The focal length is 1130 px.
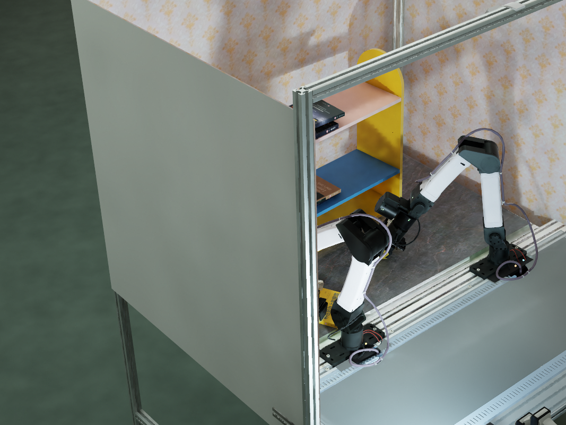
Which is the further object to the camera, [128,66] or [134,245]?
[134,245]

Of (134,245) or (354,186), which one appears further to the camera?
(354,186)

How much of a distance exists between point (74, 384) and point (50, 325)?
0.393 metres

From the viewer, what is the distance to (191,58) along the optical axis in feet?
8.747

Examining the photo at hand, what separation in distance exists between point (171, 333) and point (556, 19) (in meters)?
1.485

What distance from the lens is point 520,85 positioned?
3.590 meters

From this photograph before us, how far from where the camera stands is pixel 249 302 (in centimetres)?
288.4

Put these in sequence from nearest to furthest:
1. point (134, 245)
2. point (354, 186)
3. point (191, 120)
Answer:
point (191, 120), point (134, 245), point (354, 186)

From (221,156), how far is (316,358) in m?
0.535

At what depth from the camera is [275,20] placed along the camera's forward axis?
3.573m

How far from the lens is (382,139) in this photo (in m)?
3.714

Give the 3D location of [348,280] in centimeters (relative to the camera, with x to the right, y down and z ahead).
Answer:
(17.6, 18.4, 303.9)

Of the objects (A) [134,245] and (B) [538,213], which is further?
(B) [538,213]

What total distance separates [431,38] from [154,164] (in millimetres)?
884

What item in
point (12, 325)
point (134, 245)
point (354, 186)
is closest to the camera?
point (134, 245)

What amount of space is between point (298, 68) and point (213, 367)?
108.3cm

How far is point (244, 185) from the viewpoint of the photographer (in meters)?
2.686

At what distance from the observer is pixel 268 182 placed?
259.3 cm

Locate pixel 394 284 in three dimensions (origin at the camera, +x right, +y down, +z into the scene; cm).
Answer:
(33.9, 21.9, 342.0)

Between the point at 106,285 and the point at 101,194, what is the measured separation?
146.2cm

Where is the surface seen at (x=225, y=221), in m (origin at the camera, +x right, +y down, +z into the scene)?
(-0.145, 0.022, 2.829)

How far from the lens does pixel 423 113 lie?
400.9 centimetres

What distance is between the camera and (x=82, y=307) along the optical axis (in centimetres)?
466.4
